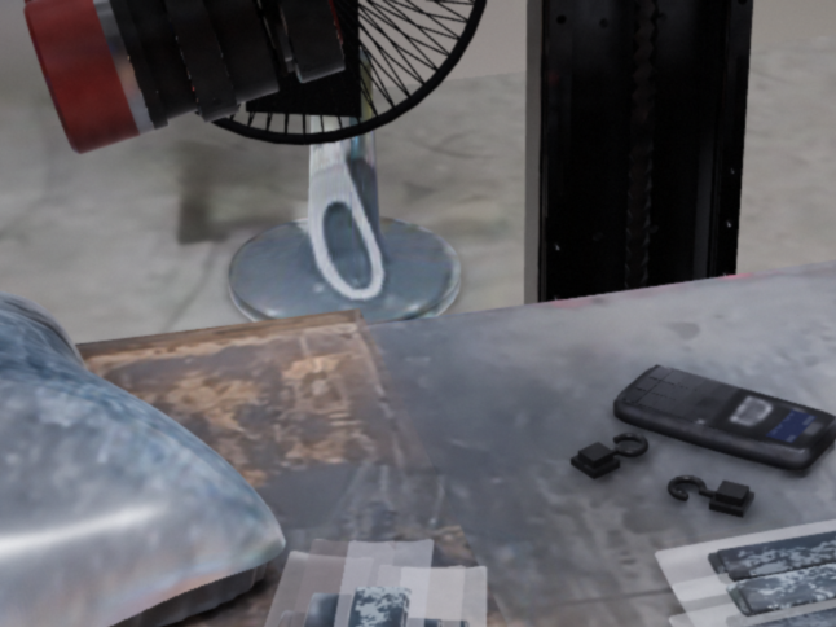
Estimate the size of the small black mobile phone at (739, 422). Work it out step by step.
Actual size ≈ 11.5 cm
Edges: (623, 389), (828, 447)
Size in the image = √((828 - 623)² + (447 - 389)²) = 213 px
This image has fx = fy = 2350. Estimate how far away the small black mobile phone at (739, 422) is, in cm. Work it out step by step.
Distance = focal length × actual size / size in the image = 2350 × 11.5 / 213 = 126.9 cm
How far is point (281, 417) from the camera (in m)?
1.239
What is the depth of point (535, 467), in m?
1.210
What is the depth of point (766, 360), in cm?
130.4
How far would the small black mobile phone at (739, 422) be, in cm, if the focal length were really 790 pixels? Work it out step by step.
Distance = focal length × actual size / size in the image = 790 × 11.5 / 213 = 42.7 cm
